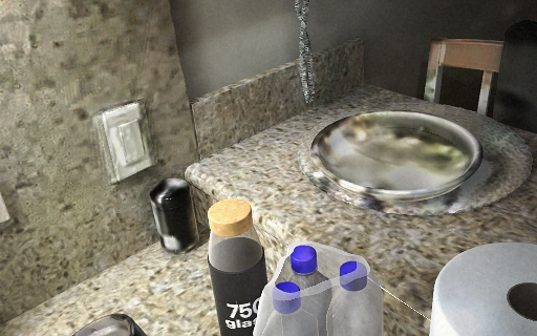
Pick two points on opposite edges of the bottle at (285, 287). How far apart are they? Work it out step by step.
Physical size ~ 2.5 cm
Edges: (276, 287), (298, 287)
Size in the image = 298 - 276 = 22 px
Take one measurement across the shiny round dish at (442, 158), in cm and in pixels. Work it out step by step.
Physical size ~ 26.3 cm
Edges: (311, 155), (483, 155)
Size in the image = 483 - 311 = 172 px
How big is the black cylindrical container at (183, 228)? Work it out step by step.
Physical size ~ 13.2 cm
Edges: (166, 178), (183, 253)
Size in the image = sqrt((183 - 166)**2 + (253 - 178)**2) = 77 px
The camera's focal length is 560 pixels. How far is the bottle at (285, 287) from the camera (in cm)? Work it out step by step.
Distance = focal length * physical size / size in the image = 560 * 2.5 / 22 = 63.6 cm
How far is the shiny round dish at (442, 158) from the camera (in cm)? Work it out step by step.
Distance = focal length * physical size / size in the image = 560 * 26.3 / 172 = 85.6 cm
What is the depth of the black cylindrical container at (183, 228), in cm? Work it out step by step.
Distance = focal length * physical size / size in the image = 560 * 13.2 / 77 = 96.0 cm
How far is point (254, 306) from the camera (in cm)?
69.0
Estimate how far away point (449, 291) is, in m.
0.434
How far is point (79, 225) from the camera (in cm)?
87.6
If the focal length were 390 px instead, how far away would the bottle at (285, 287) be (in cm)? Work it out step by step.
Distance = focal length * physical size / size in the image = 390 * 2.5 / 22 = 44.3 cm
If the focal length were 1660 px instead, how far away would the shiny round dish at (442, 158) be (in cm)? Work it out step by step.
Distance = focal length * physical size / size in the image = 1660 * 26.3 / 172 = 253.8 cm
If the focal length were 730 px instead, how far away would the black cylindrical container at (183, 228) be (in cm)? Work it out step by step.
Distance = focal length * physical size / size in the image = 730 * 13.2 / 77 = 125.1 cm
